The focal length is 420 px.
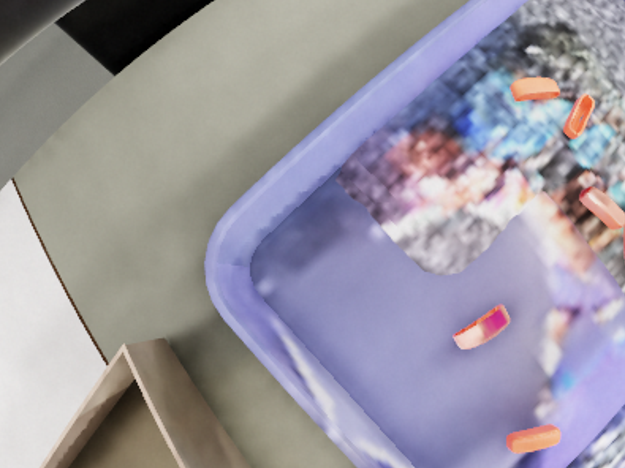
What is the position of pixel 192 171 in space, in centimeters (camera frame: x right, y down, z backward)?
(-7.6, -4.1, -26.0)

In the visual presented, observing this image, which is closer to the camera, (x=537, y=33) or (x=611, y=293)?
(x=611, y=293)

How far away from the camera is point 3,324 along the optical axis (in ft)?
0.846

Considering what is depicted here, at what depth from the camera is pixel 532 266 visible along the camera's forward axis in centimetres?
22.9

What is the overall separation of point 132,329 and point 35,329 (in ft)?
0.285

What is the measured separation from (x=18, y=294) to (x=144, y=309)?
0.380 feet

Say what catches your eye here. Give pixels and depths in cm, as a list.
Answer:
- small curved block [496, 320]: 20.9 cm

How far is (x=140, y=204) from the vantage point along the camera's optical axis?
260 mm

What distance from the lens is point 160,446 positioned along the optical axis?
0.231m

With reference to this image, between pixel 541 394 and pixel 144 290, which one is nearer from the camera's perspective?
pixel 541 394

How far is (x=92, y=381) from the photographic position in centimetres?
24.4

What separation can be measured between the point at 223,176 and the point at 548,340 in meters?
0.224

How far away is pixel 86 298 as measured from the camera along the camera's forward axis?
0.833 feet

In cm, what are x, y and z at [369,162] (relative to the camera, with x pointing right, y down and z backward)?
(3.3, -4.2, -24.0)

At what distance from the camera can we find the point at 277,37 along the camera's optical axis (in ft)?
0.887

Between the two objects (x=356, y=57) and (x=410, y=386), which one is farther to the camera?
(x=356, y=57)

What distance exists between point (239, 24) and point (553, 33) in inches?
8.72

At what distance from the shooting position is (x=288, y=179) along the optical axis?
0.227 meters
